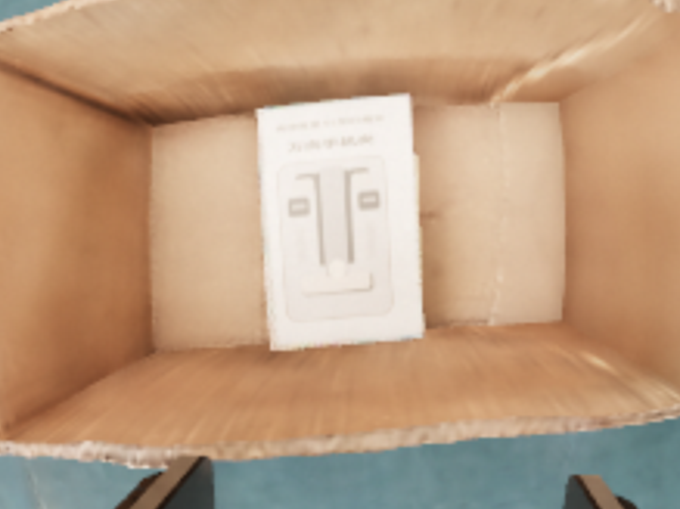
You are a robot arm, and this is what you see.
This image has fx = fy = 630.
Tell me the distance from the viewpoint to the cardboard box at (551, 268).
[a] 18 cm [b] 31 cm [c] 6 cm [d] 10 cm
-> b
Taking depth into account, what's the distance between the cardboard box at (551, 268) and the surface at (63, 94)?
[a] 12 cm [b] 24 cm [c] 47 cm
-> b
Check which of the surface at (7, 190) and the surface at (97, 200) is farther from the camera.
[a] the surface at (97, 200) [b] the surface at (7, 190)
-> a
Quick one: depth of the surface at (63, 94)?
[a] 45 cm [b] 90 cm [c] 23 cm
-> c
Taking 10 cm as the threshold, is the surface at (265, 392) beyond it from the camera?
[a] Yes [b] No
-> a
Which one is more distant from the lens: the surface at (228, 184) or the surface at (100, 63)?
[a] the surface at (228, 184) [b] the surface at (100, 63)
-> a
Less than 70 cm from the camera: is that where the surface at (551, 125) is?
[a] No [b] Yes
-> b
